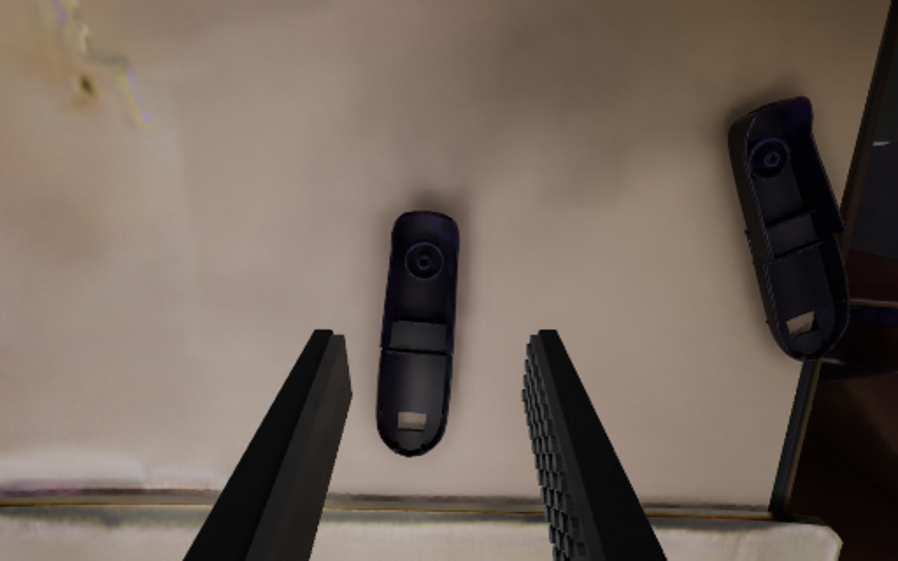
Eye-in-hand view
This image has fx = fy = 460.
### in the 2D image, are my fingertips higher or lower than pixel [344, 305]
lower

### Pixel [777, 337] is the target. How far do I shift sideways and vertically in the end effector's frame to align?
right: 13.0cm, then down: 3.0cm

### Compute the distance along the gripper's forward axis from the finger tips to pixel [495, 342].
5.9cm

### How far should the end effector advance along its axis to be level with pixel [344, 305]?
6.2cm

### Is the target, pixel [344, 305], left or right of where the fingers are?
left

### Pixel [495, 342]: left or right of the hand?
right

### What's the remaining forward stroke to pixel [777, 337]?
5.2cm

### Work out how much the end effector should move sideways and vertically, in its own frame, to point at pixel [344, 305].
left: 3.8cm, then down: 2.2cm

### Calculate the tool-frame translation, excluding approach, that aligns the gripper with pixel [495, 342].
right: 2.2cm, then down: 3.8cm

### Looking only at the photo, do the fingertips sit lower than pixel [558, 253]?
yes

